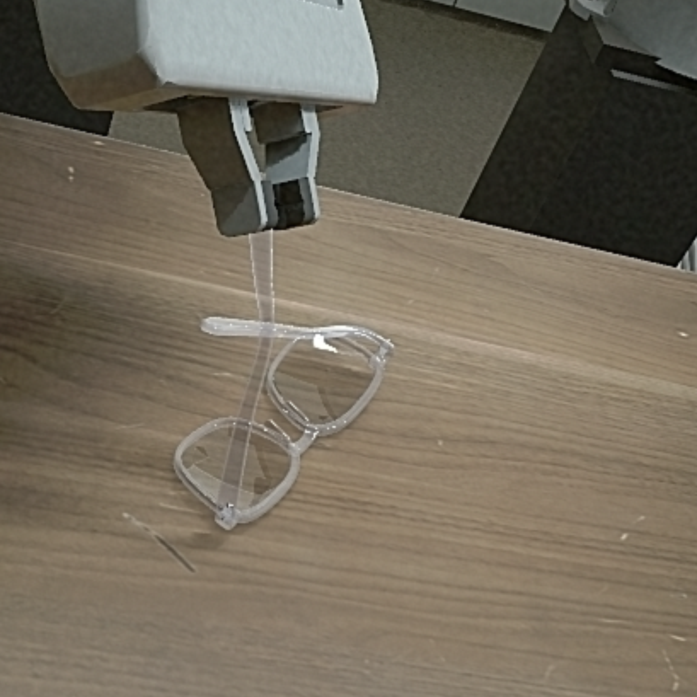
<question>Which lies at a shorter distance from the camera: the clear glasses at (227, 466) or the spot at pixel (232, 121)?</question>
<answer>That's the spot at pixel (232, 121).</answer>
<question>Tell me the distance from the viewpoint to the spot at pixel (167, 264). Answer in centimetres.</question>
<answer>The camera is 64.2 cm from the spot at pixel (167, 264).</answer>
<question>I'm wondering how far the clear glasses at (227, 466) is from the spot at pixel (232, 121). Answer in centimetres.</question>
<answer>14.5 cm or so.</answer>
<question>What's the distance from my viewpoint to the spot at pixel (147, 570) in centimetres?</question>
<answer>Around 50.7 cm.</answer>
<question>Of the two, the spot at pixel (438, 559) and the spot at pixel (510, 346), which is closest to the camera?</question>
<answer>The spot at pixel (438, 559), by the look of it.</answer>
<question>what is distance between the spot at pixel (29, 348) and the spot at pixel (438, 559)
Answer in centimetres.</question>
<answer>I get 20.4 cm.</answer>
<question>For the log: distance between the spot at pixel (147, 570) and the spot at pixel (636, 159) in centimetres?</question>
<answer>About 65.7 cm, straight-line.</answer>
